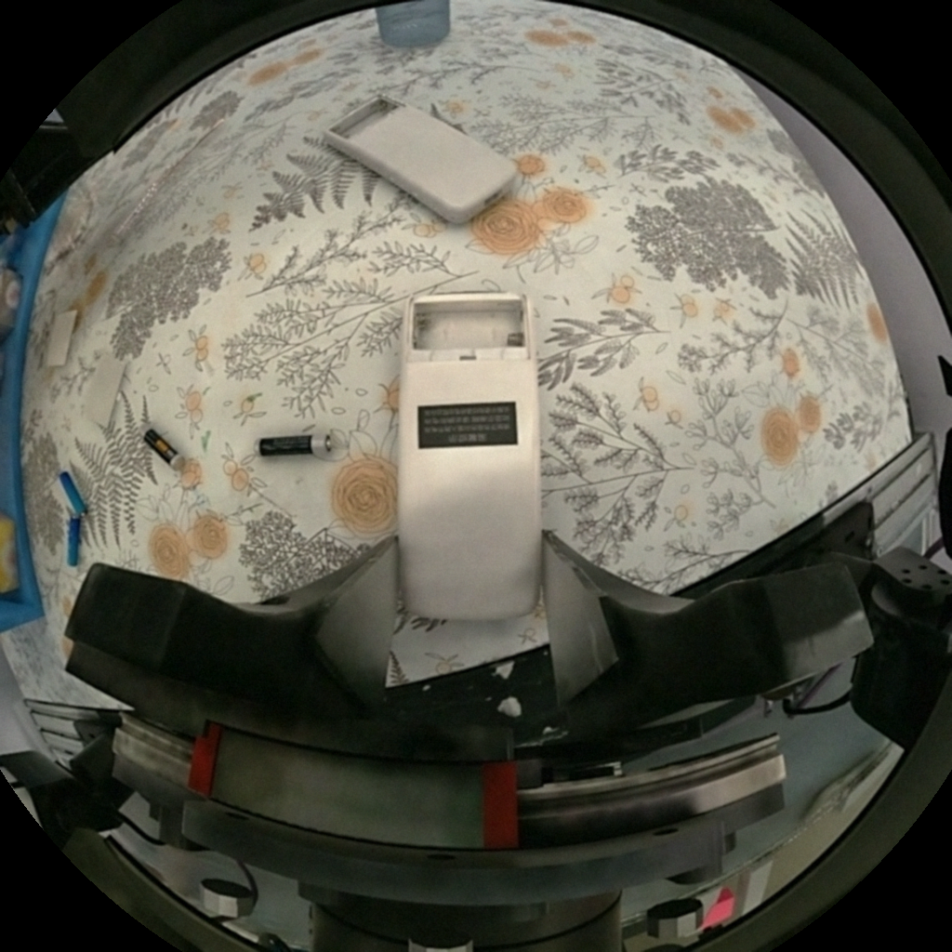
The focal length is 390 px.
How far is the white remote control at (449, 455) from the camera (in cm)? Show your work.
Real size ≈ 5.3 cm
Endpoints: (397, 455), (540, 455)
Apparent size = 540 - 397 = 143 px
Depth = focal length * real size / apparent size = 390 * 5.3 / 143 = 14.5 cm
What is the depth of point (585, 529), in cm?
19.6
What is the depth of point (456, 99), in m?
0.185
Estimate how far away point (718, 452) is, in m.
0.198
